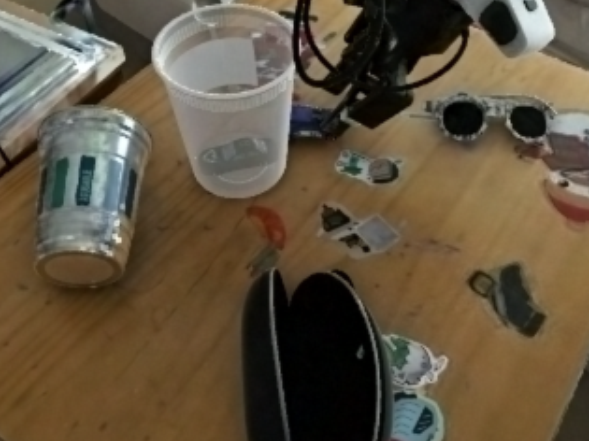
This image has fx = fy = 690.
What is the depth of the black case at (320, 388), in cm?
43.9
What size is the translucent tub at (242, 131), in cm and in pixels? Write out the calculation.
Actual size ≈ 16.4 cm
Opposite edges: (223, 4), (223, 195)
Apparent size = 195 - 4 = 191 px
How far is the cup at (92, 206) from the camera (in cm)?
54.9
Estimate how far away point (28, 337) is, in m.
0.52
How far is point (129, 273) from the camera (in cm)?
55.7
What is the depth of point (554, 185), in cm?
63.0
